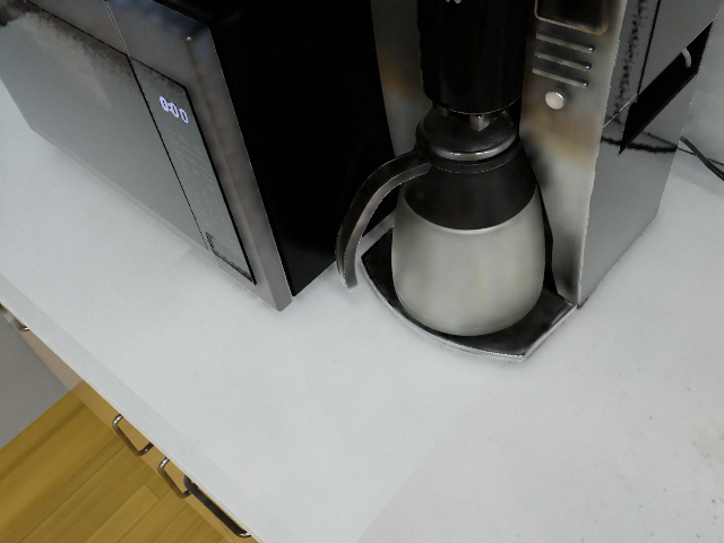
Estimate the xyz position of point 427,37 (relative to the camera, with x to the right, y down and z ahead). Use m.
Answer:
(0.046, -0.164, 0.482)

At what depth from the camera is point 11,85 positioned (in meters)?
0.846

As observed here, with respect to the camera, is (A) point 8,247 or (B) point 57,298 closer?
(B) point 57,298

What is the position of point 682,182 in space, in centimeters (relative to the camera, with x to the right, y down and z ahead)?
(36.0, -10.0, 76.9)

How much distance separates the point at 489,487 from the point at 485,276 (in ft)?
0.579

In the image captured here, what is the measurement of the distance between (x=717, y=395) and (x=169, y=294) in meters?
0.549

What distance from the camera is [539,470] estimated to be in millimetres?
575

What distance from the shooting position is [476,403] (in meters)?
0.621

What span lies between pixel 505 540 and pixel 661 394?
19.5cm

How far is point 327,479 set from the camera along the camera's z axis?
590mm

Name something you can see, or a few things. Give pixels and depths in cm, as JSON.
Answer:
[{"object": "coffee carafe", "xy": [479, 210], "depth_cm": 55.4}, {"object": "drawer", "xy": [233, 525], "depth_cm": 69.4}]

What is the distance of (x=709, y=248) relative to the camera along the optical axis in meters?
0.705

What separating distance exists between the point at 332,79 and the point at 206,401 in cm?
32.0

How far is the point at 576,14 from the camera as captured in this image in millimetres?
427

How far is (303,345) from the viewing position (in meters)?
0.684

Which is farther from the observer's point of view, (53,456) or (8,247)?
(53,456)

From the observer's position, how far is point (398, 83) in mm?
594

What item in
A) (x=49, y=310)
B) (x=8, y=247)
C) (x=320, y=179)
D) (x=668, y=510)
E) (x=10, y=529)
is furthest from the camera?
(x=10, y=529)
